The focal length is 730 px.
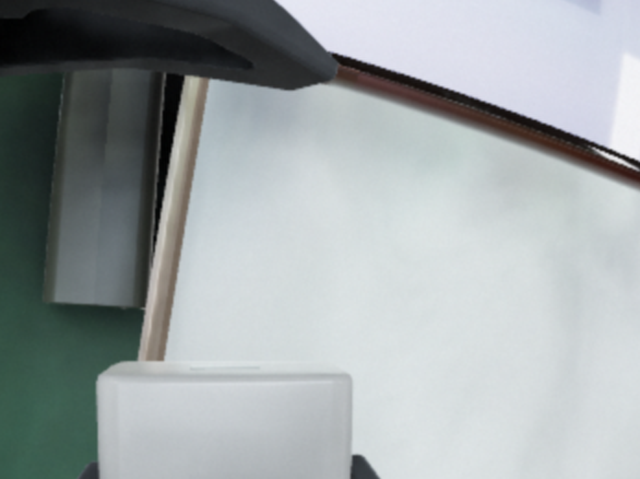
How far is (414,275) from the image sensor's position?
8.54 inches

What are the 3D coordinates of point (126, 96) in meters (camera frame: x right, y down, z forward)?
(-0.100, -0.076, 0.367)

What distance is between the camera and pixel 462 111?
14.3 centimetres

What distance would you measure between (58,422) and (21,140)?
6.24 inches

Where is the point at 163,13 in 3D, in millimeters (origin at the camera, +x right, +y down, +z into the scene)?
(-21, -32, 98)

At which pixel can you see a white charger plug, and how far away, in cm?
(187, 454), 11.6 cm

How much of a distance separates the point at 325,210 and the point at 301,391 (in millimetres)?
90

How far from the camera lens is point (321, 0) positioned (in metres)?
0.141

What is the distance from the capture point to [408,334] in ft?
0.714

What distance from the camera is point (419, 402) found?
0.218 meters

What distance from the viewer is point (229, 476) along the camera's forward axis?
0.382 ft

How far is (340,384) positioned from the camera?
12.0cm

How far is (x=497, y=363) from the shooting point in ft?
0.737

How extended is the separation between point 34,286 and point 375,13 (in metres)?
0.291
